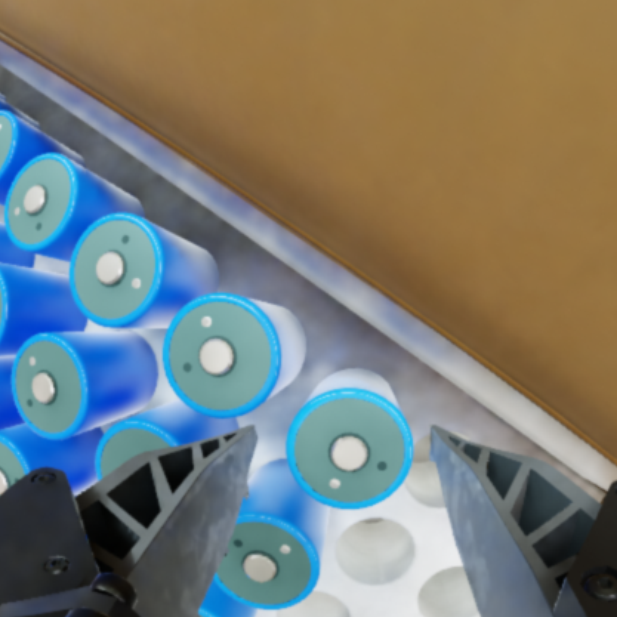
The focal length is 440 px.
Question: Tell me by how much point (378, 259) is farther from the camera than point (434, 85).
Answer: about 3.1 centimeters

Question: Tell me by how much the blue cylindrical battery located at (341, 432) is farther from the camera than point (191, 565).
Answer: about 6.1 centimeters

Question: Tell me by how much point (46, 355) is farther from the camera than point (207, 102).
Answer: about 6.9 centimeters

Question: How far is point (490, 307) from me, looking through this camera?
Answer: about 6.9 centimeters

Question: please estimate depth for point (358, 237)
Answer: about 7.7 centimeters

